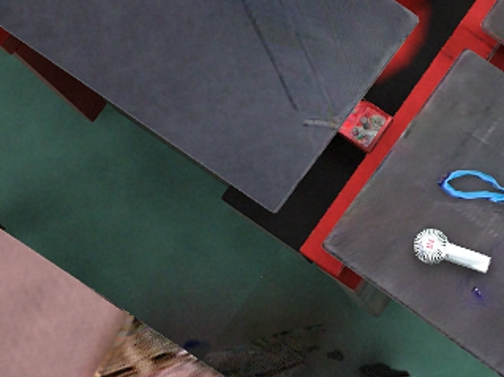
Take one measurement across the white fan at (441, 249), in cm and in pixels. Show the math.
True size ≈ 13.6 cm
Opposite edges: (415, 241), (488, 265)
Apparent size = √((488 - 415)² + (265 - 241)²) = 77 px
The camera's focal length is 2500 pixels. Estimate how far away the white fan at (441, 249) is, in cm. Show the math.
Depth = focal length × true size / apparent size = 2500 × 13.6 / 77 = 441.6 cm
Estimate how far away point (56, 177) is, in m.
5.404
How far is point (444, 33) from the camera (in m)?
4.665
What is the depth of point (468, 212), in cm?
449.6
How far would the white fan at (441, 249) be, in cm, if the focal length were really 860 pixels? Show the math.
Depth = focal length × true size / apparent size = 860 × 13.6 / 77 = 151.9 cm
